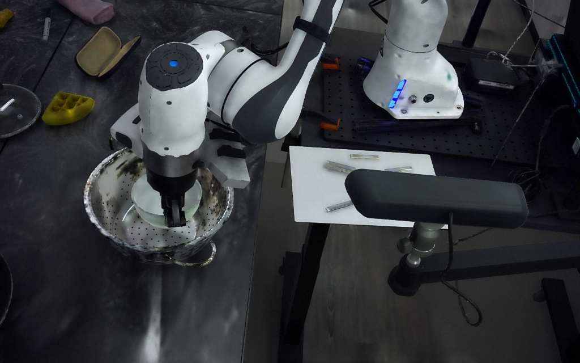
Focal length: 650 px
the toy waffle at (x=63, y=104) ↔ the open glasses case at (x=100, y=62) distance - 0.19 m
the toy waffle at (x=63, y=104) camera depth - 1.32 m
the spot at pixel (x=515, y=350) depth estimate - 2.34 m
